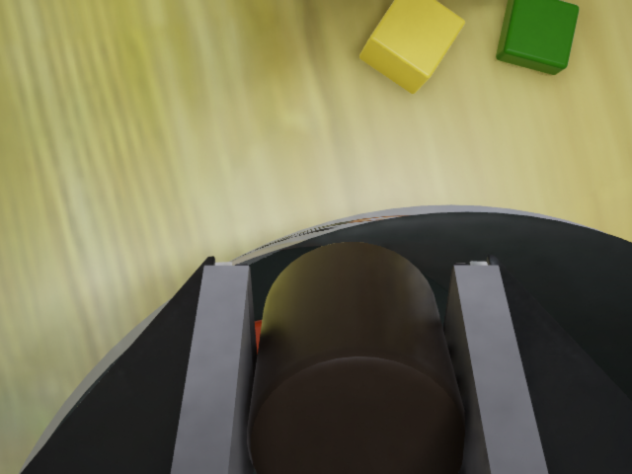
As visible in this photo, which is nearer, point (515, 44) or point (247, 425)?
point (247, 425)

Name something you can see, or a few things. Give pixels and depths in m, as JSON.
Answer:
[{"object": "green cube block", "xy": [546, 40], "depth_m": 0.367}, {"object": "yellow cube block", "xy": [394, 45], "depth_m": 0.343}]

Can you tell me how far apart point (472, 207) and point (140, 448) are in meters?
0.097

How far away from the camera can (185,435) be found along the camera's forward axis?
88 millimetres

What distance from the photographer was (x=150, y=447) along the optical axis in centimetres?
8.8

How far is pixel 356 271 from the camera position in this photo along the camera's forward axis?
0.115 metres

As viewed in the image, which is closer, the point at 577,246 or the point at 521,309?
the point at 521,309

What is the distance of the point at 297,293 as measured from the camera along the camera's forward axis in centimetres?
11.4

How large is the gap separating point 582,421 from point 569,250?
0.100 m

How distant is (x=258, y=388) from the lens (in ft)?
0.335

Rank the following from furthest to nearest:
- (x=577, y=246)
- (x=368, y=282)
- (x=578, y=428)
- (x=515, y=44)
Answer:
(x=515, y=44), (x=577, y=246), (x=368, y=282), (x=578, y=428)

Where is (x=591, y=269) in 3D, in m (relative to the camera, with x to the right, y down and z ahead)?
(0.066, 0.008, 0.193)

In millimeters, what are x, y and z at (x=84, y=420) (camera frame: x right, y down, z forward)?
(-26, 20, 90)

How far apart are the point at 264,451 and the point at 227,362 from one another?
0.013m

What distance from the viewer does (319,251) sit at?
12.3cm

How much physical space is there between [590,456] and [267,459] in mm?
39

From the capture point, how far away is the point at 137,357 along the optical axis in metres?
0.097

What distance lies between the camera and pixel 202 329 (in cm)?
10.0
